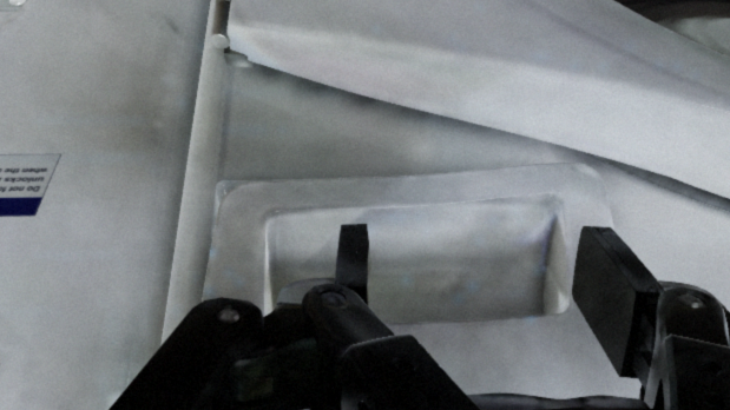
[request] the spot at (724, 385) further from lens than the spot at (461, 113)
[reply] No
[request] From this vantage point, how far off is the spot at (533, 258)? Answer in a sentence.
[reply] I'd estimate 23.7 cm.
[request] Give me the depth of the spot at (711, 321). Tell me briefly.
[reply] Roughly 11.7 cm.
[request] What's the spatial distance between the spot at (455, 7) and the spot at (633, 357)? Tell me briefly.
[reply] Around 15.8 cm.
